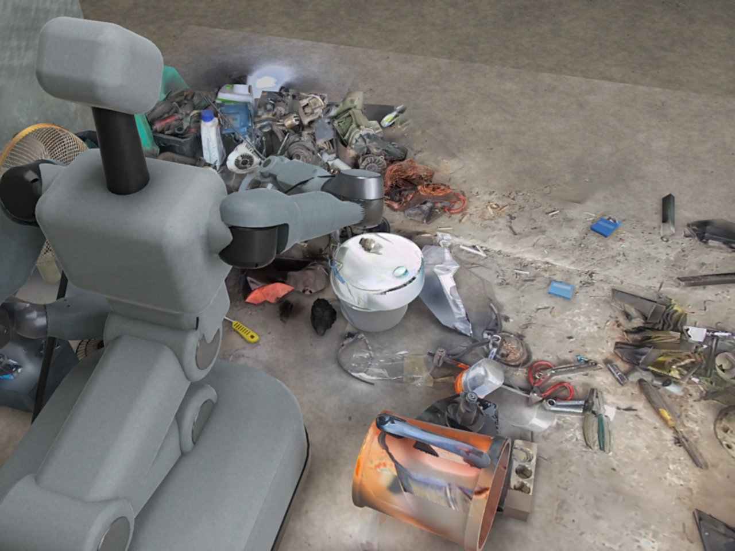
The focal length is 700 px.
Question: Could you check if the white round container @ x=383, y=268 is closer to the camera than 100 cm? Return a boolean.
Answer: false

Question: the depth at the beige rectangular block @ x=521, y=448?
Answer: I'd estimate 167 cm.

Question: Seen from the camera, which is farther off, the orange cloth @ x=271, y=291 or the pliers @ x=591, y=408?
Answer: The orange cloth is farther.

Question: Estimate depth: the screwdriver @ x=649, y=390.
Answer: 181 cm or so.

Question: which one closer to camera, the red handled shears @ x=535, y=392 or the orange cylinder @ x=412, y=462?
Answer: It looks like the orange cylinder is nearer.

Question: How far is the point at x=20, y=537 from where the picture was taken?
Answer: Depth: 116 cm.

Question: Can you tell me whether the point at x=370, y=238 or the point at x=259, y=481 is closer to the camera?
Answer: The point at x=259, y=481, I think.

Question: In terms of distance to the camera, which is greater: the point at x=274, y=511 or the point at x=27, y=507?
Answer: Looks like the point at x=274, y=511.

